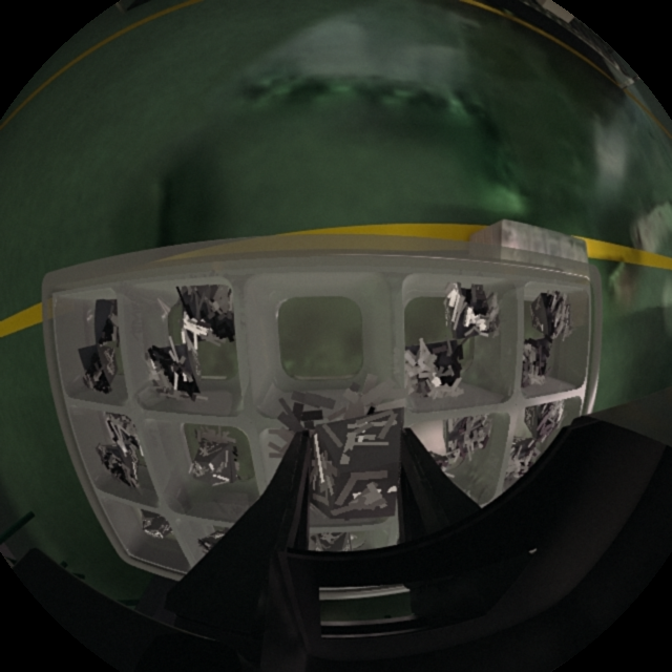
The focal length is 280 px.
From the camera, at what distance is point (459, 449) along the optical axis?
0.21 m

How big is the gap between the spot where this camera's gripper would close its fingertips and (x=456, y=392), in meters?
0.14

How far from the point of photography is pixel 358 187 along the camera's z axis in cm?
74.3

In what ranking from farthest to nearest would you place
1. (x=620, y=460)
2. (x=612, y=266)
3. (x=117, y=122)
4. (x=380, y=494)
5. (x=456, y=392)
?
1. (x=612, y=266)
2. (x=117, y=122)
3. (x=456, y=392)
4. (x=380, y=494)
5. (x=620, y=460)

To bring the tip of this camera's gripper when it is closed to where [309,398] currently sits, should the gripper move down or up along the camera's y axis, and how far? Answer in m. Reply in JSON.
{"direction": "up", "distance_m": 0.019}

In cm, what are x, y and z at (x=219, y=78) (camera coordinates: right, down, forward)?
(-45.2, -100.5, 66.6)

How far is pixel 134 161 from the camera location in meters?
0.69

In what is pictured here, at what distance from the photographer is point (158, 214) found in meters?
0.72

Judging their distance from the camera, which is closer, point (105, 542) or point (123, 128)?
point (123, 128)

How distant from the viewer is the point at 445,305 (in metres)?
0.22

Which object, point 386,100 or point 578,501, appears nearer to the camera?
point 578,501

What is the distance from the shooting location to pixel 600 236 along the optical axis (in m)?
0.79

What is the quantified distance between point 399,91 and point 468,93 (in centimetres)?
31.7

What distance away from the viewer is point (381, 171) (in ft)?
2.43

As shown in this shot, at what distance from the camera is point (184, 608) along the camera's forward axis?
30 millimetres

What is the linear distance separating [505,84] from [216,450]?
161.5 centimetres

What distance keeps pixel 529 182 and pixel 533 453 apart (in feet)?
3.44

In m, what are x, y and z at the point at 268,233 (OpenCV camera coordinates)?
(-0.197, -0.297, 0.746)

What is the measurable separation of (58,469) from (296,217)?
1712 mm

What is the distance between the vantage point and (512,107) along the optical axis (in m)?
0.72

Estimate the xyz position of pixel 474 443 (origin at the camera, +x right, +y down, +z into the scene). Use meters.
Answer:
(0.127, 0.099, 0.217)

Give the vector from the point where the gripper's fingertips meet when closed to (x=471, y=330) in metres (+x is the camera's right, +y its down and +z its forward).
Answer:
(0.099, -0.048, 0.090)

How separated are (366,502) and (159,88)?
145.7 centimetres

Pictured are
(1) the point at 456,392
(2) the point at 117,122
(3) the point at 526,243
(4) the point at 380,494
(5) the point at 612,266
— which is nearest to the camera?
(4) the point at 380,494

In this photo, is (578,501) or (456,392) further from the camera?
(456,392)

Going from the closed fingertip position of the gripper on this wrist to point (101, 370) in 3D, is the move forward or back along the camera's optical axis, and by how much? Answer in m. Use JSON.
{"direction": "forward", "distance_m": 0.084}

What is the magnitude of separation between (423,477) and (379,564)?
0.241ft
